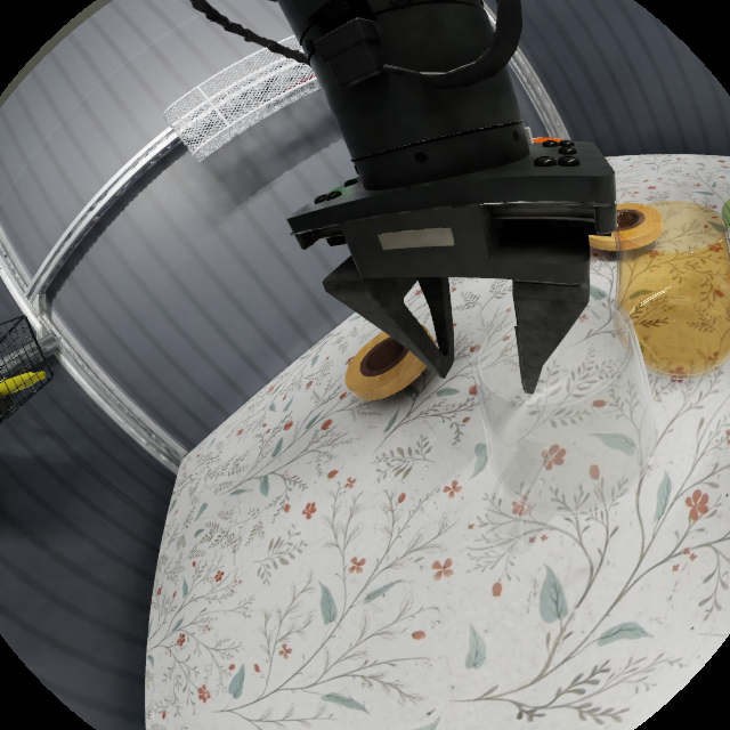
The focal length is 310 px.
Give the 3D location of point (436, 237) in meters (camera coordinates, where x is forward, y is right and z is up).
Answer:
(0.073, 0.018, 0.032)

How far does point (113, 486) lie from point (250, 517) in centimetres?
31.1

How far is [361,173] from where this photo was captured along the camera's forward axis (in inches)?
3.25

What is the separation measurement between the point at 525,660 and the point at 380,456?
18.8cm

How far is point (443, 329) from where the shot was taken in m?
0.15

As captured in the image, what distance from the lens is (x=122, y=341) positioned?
469 millimetres

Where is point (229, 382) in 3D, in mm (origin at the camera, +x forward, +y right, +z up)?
(568, -262, -34)

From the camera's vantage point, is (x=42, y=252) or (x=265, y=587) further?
(x=42, y=252)

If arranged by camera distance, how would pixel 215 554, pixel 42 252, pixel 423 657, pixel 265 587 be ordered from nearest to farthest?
pixel 423 657, pixel 265 587, pixel 215 554, pixel 42 252

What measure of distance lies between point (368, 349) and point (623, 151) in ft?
2.55

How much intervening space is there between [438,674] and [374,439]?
7.73 inches

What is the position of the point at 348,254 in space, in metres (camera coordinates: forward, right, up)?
(0.550, -0.030, 0.202)

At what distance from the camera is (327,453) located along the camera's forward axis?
0.29 meters

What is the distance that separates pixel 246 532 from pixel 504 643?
25.6 centimetres

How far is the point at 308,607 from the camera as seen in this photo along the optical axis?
0.17m

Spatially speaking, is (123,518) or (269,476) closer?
(269,476)

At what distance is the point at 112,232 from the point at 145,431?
0.39m

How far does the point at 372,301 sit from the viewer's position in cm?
10.8

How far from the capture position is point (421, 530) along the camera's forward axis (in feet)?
0.58

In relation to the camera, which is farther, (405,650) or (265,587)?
(265,587)

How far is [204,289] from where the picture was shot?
1.616ft

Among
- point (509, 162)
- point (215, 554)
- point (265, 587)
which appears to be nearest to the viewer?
point (509, 162)

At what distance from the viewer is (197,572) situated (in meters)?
0.26
